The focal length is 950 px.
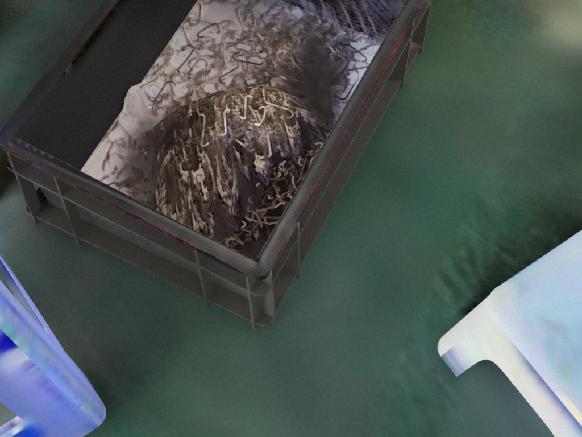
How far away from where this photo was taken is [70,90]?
2.604 ft

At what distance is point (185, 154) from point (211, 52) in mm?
149

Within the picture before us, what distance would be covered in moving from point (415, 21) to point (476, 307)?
0.279m

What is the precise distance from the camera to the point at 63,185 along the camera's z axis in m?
0.753

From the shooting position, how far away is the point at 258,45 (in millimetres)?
916

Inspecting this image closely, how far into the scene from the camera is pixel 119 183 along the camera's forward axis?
33.33 inches

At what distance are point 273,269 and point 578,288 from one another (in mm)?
224

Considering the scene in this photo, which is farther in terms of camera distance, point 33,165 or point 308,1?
point 308,1

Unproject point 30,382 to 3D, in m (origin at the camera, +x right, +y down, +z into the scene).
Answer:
(-0.178, 0.112, 0.651)

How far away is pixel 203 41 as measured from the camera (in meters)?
0.918

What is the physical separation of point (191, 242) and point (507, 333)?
0.237 metres

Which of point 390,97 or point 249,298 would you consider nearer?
point 249,298

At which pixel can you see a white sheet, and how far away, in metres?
(315, 57), 0.911 metres

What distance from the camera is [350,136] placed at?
30.96 inches

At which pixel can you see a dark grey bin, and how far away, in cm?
(46, 115), 77.6 cm

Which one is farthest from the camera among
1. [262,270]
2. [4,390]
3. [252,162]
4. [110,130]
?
[110,130]

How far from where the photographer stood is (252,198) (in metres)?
0.807

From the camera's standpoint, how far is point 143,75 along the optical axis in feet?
2.942

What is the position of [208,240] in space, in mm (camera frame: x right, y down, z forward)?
(-61, 16, 708)
